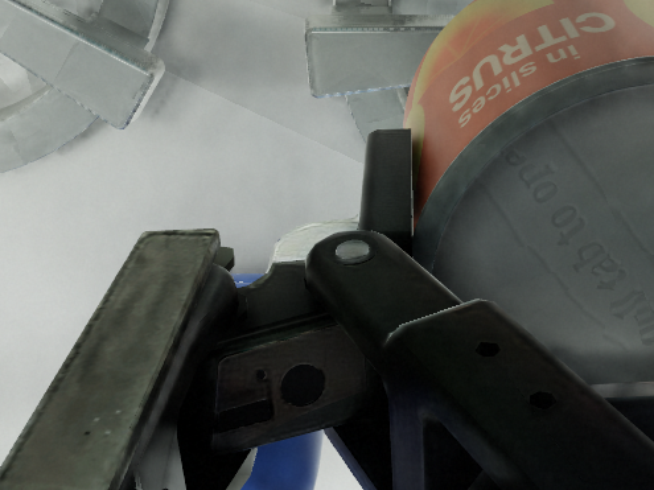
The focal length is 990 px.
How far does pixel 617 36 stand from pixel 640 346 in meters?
0.05

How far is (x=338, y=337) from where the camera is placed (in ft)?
0.39

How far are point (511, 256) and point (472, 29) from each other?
0.04 meters

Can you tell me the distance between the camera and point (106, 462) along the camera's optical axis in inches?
3.42

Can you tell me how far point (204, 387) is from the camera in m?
0.12

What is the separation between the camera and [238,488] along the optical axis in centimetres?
12.4

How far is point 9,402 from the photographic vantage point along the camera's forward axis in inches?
12.02

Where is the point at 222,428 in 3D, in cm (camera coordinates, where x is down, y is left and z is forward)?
(2.2, 1.2, 12.1)

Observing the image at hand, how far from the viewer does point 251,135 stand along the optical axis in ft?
0.85

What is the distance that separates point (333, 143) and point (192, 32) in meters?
0.05

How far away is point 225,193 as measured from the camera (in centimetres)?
26.7

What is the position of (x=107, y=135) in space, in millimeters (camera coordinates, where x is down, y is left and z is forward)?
(-29, 57, 261)

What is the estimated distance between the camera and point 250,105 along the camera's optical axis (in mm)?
254

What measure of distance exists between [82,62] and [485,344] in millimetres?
154

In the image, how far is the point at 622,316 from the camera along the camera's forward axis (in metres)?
0.15

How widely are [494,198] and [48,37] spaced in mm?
125

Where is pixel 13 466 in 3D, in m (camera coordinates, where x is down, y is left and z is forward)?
(0.018, 0.026, 0.088)

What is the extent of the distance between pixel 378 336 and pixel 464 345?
0.51 inches
